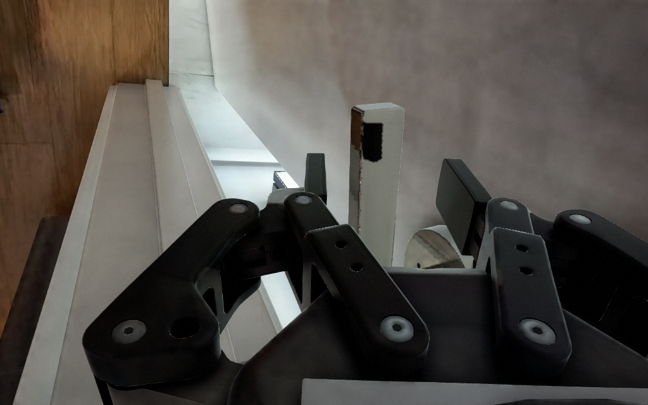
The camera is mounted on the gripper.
How far does the surface at [573, 38] lie from the point of view of this shot (centimetres)?
15.3 cm.
Compute the depth of the surface at [21, 357] in camera coordinates. Report lengths in centimetres.
66.5 cm.
depth check: the surface at [475, 74] beyond the surface at [231, 400]?
Yes.
Checking: how far is the surface at [366, 283] from my camera right now (centimetres)?
8.5 cm.
Is the surface at [432, 101] nearer to the point the photo was taken from than the surface at [435, 330]?
No.
